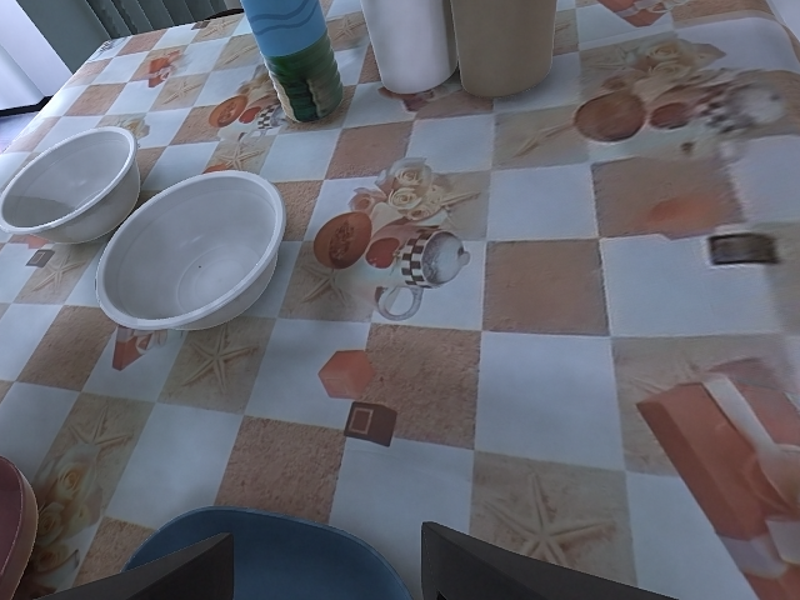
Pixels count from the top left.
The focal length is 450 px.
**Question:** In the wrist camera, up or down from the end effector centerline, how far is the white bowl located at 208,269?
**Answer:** Up: 7.0 cm.

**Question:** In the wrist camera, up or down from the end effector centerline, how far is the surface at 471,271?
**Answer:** Up: 6.6 cm.

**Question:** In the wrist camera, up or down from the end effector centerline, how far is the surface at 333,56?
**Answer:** Up: 25.5 cm.

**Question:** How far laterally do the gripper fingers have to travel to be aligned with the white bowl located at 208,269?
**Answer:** Left: 9.5 cm.

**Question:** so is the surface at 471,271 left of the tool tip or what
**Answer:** No.

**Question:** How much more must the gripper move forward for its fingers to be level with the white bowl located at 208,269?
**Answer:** 24.4 cm.

